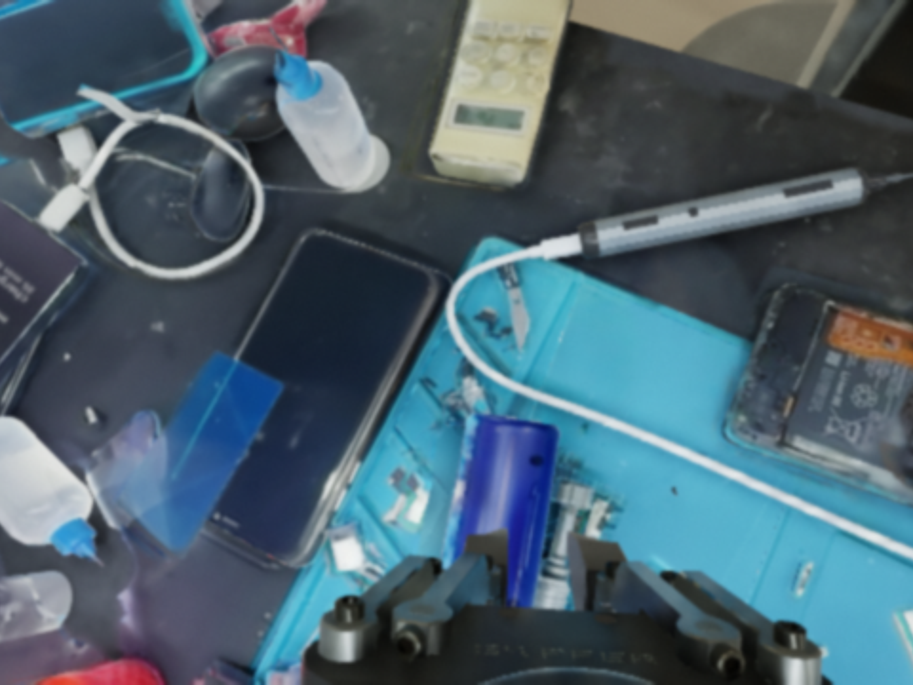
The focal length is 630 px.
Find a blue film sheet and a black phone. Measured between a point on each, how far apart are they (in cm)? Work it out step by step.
Blue film sheet: at (217, 398), depth: about 30.3 cm
Black phone: at (368, 311), depth: about 30.6 cm
Gap across the image: about 8.3 cm
Depth gap = 30.6 - 30.3 = 0.3 cm
Straight-line distance = sqrt(gap across the image^2 + depth gap^2) = sqrt(8.3^2 + 0.3^2) = 8.3 cm
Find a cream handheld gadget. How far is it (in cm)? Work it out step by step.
Position in the image: (520, 50)
Edges: (449, 73), (549, 98)
Size in the image = sqrt((549 - 449)^2 + (98 - 73)^2) = 103 px
Real size: about 5.2 cm
Depth = focal length * real size / size in the image = 630 * 5.2 / 103 = 31.8 cm
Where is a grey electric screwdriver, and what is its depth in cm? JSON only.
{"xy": [782, 206], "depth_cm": 28.4}
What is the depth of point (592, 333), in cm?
29.7
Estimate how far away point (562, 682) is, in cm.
8.2
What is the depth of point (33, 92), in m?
0.330
